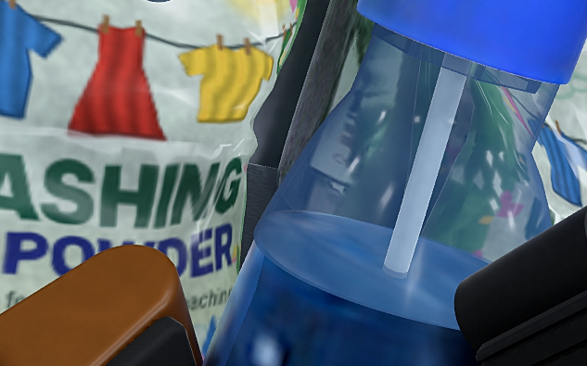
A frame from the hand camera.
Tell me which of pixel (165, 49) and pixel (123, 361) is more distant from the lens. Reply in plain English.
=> Pixel (165, 49) is deeper.
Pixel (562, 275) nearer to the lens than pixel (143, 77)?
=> yes
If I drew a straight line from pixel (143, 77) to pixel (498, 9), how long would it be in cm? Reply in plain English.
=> Roughly 20.5 centimeters in a straight line.
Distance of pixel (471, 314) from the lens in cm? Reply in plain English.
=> It's 11.6 centimeters away.
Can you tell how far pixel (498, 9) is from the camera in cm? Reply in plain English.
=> Its depth is about 11.4 centimeters.
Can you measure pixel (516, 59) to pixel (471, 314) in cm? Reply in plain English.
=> That's roughly 3.3 centimeters.
